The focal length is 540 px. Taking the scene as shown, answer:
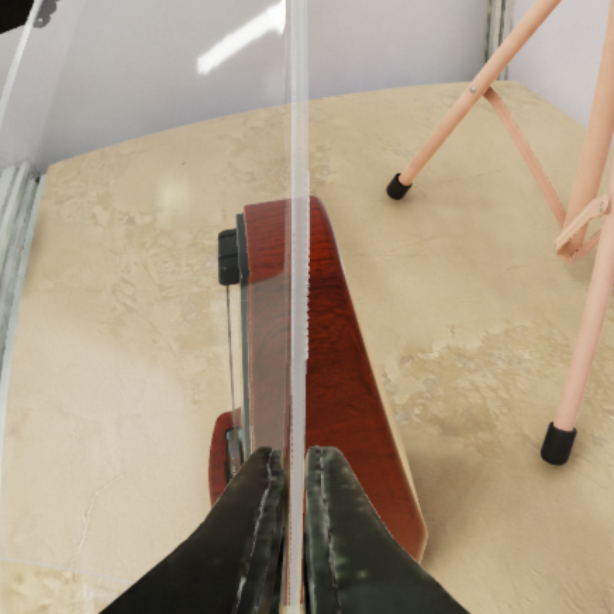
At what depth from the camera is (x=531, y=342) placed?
0.375m

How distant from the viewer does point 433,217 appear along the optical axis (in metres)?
0.494

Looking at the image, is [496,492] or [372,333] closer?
[496,492]

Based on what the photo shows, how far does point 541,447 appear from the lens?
311 millimetres

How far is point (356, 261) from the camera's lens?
45.3 centimetres

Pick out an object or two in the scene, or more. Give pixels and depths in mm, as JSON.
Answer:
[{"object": "clear plastic metronome cover", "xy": [173, 130], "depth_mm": 89}]

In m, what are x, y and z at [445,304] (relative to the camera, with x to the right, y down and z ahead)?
(0.106, -0.003, 0.409)

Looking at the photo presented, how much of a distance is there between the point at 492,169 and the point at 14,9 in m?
0.478

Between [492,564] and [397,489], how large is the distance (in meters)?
0.112

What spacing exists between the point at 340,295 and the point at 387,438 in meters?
0.063

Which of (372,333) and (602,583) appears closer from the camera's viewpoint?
(602,583)

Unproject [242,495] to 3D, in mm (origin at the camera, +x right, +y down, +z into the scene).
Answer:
(-9, 25, 70)

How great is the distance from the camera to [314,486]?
73mm

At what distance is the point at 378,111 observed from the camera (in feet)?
2.228

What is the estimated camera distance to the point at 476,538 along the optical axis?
10.72 inches

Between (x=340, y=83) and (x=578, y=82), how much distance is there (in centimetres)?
34.2

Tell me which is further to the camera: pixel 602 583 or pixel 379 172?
pixel 379 172

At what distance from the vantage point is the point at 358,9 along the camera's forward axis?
0.702m
